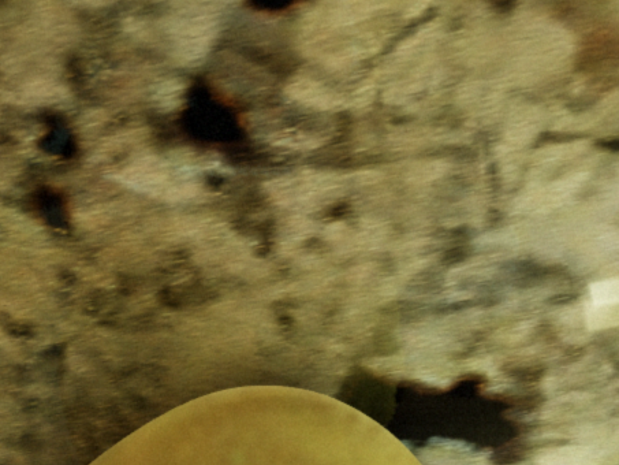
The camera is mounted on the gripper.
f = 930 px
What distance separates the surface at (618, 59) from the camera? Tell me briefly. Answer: The surface at (618, 59) lies at roughly 11.9 centimetres from the camera.
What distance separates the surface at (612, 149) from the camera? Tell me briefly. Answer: The surface at (612, 149) lies at roughly 12.5 centimetres from the camera.
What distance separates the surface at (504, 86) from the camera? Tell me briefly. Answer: The surface at (504, 86) lies at roughly 12.0 centimetres from the camera.
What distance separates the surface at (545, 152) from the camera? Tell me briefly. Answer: The surface at (545, 152) lies at roughly 12.5 centimetres from the camera.
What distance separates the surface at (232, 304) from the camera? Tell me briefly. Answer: The surface at (232, 304) lies at roughly 13.2 centimetres from the camera.
